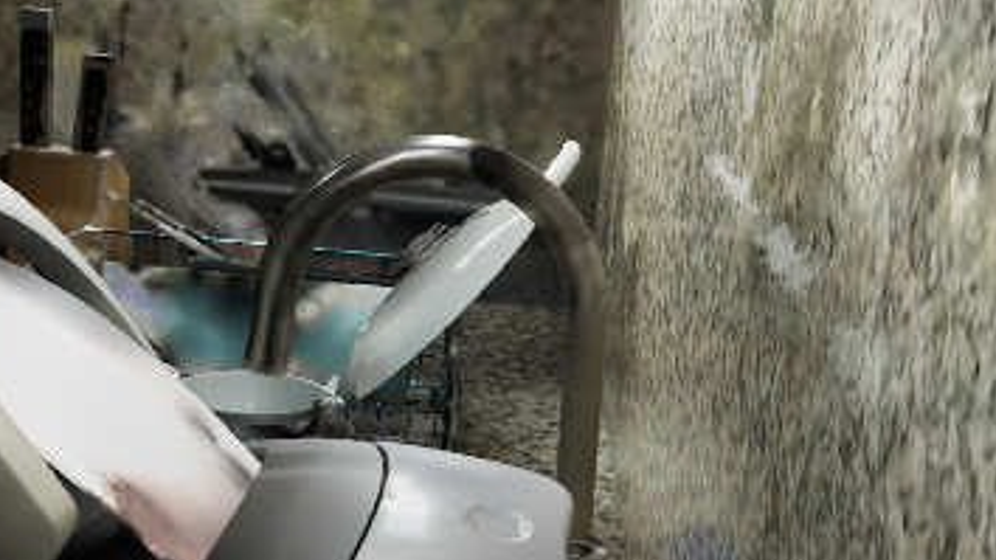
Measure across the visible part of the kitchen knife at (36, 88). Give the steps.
Physical span: about 14.0 cm
Edge pixels: (36, 8), (36, 146)
Apparent span = 146 - 8 = 138 px
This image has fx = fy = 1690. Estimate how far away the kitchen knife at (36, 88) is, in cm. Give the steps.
Depth = focal length * physical span / apparent span = 1690 * 14.0 / 138 = 171.4 cm
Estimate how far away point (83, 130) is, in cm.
176.0
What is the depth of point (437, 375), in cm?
178.6
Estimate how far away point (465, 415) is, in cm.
165.9
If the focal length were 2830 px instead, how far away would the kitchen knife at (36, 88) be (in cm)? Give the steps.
Depth = focal length * physical span / apparent span = 2830 * 14.0 / 138 = 287.1 cm
